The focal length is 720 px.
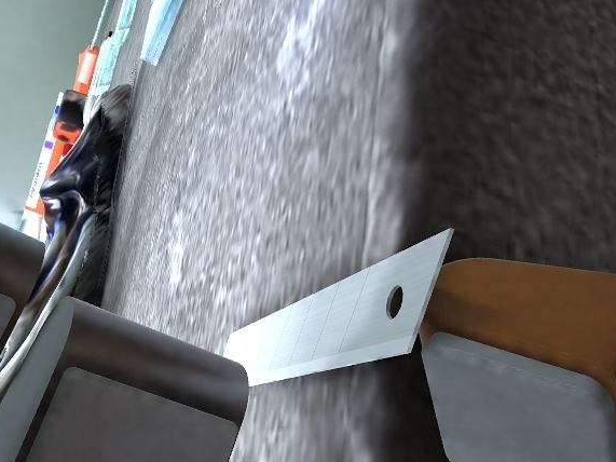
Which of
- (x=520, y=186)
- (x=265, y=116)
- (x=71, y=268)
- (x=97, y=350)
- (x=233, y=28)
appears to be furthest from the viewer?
(x=71, y=268)

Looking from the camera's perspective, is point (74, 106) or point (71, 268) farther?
point (74, 106)

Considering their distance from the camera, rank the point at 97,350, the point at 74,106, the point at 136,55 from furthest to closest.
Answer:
1. the point at 74,106
2. the point at 136,55
3. the point at 97,350

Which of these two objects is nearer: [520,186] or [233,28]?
[520,186]

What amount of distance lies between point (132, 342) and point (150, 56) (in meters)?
0.407

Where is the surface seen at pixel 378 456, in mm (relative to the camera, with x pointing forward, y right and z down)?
(112, 11, 35)

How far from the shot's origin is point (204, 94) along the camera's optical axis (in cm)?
30.3

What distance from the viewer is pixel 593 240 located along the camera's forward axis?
0.140 m

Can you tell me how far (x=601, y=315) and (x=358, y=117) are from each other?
0.242ft

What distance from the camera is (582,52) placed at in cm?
15.5

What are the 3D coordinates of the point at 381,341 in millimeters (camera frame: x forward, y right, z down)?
(99, 10, 15)

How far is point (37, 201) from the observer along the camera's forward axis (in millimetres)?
1342

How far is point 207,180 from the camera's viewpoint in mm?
255

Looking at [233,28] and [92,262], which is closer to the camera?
[233,28]

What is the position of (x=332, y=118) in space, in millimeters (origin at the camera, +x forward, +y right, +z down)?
(160, 6, -25)

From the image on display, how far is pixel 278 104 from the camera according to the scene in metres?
0.200

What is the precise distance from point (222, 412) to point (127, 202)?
0.346 metres

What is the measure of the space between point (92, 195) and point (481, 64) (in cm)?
39.5

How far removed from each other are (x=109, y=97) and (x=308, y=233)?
44.2 cm

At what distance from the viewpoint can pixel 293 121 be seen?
184 mm

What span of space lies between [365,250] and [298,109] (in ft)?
0.217

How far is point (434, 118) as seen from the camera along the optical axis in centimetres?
13.3

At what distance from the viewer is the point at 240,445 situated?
0.160 meters
